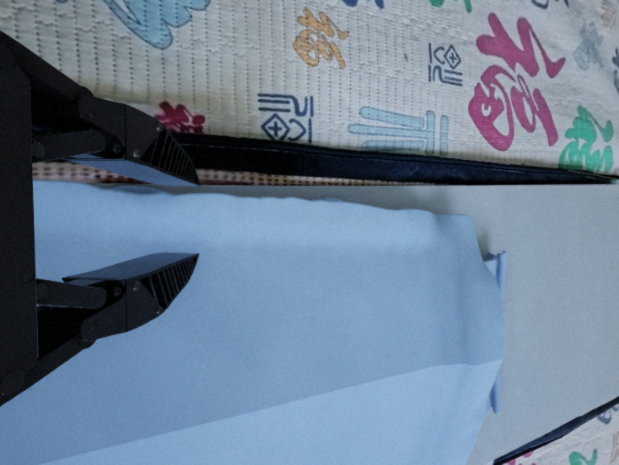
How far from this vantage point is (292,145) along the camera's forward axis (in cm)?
28.6

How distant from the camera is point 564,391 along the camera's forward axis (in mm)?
465

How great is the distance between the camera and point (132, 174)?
0.463ft

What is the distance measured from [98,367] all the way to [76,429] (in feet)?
0.119

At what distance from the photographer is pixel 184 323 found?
0.671 ft

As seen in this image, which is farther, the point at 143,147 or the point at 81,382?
the point at 81,382

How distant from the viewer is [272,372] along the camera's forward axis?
22.2 centimetres

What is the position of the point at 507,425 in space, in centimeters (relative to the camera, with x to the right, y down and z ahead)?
(29.8, 29.0, 41.6)

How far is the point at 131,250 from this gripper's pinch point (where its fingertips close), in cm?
5.6

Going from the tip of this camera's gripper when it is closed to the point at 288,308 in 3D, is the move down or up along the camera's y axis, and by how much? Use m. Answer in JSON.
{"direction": "down", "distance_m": 0.073}

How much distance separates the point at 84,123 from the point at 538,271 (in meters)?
0.555

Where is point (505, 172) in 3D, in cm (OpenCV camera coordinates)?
(28.2, -8.6, 39.7)

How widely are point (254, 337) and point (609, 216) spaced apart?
65.2 centimetres

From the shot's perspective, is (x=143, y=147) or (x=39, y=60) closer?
(x=39, y=60)

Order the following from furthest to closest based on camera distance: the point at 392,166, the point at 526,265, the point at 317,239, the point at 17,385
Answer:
the point at 526,265 > the point at 392,166 > the point at 317,239 > the point at 17,385

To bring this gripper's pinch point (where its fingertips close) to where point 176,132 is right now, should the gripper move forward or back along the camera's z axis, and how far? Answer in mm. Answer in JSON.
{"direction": "forward", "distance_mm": 74}

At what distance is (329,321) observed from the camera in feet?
0.812

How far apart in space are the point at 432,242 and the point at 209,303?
237 mm

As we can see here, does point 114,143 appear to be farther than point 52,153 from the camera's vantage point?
Yes

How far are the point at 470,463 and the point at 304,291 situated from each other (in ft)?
1.275

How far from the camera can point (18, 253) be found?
63mm

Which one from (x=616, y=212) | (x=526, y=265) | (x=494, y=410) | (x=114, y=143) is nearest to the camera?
(x=114, y=143)

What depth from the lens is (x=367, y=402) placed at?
0.263 meters

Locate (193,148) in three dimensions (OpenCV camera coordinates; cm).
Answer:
(-10.7, -7.8, 25.5)

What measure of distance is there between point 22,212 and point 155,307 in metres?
0.080

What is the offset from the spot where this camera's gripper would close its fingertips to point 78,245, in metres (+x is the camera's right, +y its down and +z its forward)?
(-0.076, 0.017, 0.012)

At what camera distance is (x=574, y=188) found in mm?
451
